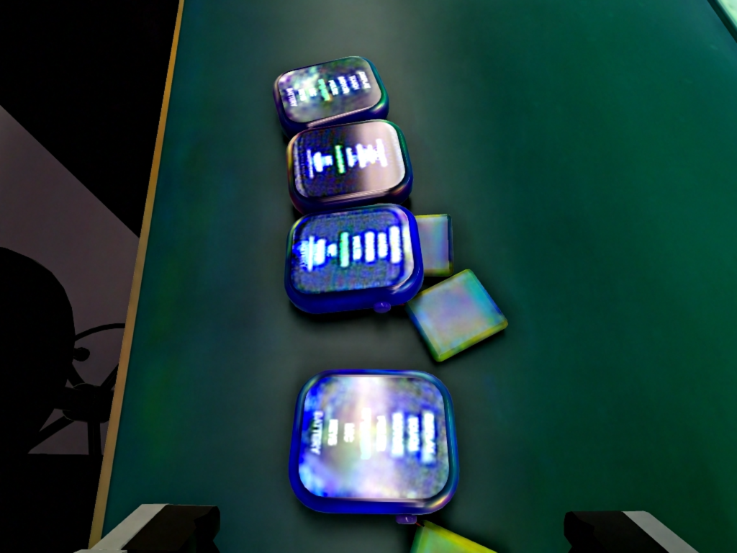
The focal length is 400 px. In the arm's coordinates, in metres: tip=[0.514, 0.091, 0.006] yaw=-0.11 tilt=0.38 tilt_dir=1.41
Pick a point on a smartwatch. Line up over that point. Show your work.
Smartwatch: at (325, 168)
Spot straight below the gripper: (383, 511)
Gap right in the picture ≈ -0.023 m
Gap up in the picture ≈ 0.121 m
Picture right, in the arm's axes = (cos(yaw), sin(yaw)) = (cos(-0.11), sin(-0.11)) = (0.994, -0.110)
Picture up, in the arm's axes = (-sin(yaw), cos(yaw)) = (0.110, 0.994)
Move = gap right · picture right + gap up · picture up = -0.023 · (0.994, -0.110) + 0.121 · (0.110, 0.994) = (-0.010, 0.123) m
Target = tip + move = (0.514, 0.091) + (-0.010, 0.123) = (0.504, 0.214) m
Distance to move = √((-0.010)² + 0.123²) = 0.123 m
Lined up to begin with (within 0.02 m)? 0.123 ≥ 0.02, so no
